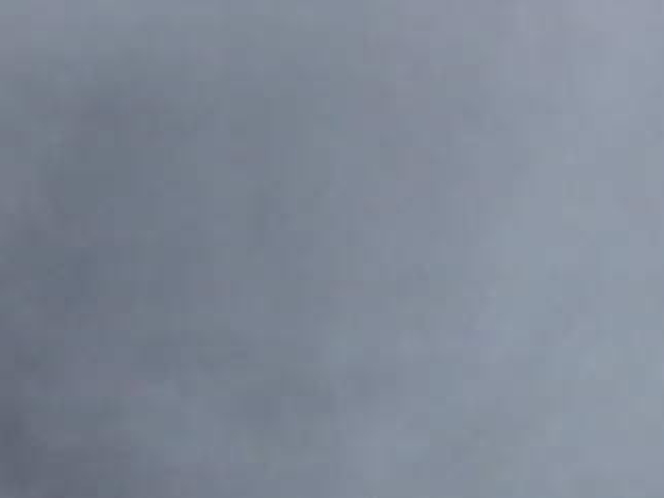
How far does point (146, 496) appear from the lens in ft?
0.294

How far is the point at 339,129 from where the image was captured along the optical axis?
1.90 inches

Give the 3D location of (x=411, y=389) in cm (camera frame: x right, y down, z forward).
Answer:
(1.0, 1.7, 7.5)

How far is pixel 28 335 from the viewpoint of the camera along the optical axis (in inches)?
2.39

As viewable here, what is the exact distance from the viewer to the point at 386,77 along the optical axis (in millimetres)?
46

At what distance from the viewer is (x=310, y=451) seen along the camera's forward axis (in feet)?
0.272

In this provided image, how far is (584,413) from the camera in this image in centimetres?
8.6

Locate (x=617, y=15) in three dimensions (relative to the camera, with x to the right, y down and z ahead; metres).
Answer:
(0.023, -0.019, 0.043)

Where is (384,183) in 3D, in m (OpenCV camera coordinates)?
(0.005, -0.006, 0.053)

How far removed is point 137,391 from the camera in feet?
0.227

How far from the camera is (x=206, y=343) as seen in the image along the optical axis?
6.4 centimetres

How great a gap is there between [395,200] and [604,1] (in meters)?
0.025

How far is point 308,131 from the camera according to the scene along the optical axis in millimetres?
48
